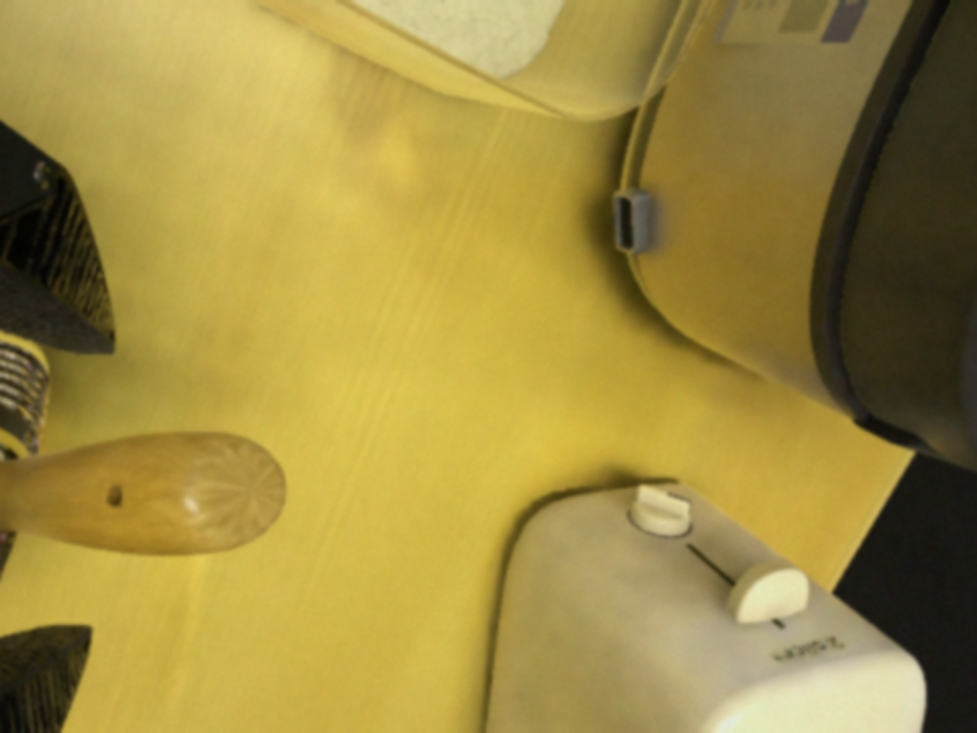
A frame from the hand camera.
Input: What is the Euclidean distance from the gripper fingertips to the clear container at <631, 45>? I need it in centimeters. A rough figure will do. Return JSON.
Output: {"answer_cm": 22}
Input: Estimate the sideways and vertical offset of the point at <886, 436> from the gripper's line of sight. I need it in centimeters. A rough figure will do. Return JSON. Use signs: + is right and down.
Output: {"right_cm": 23, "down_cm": -2}
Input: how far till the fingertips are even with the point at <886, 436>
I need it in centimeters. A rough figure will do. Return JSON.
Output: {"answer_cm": 9}
